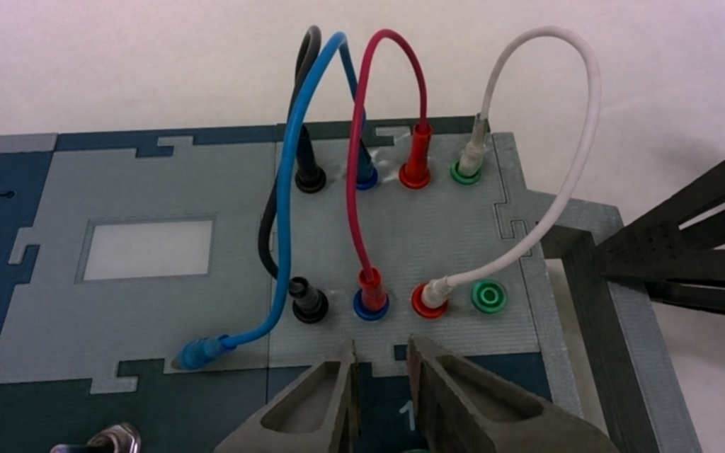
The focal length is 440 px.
> What depth does the camera see the blue wire plug at <200, 355> at? Measure in millimetres.
approx. 135 mm
> Quick one: depth of the white wire at <566, 190>? Measure in millimetres.
approx. 102 mm
> Is the surface at <263, 97> further away from the camera than the red wire plug at <418, 146>? Reply YES or NO.
YES
> How far into the scene is the black wire plug at <301, 156>, counting from the camera? Measure in millimetres.
approx. 169 mm
> Which sits closer to the camera, the surface at <51, 401> or the surface at <417, 41>, in this frame?
the surface at <51, 401>
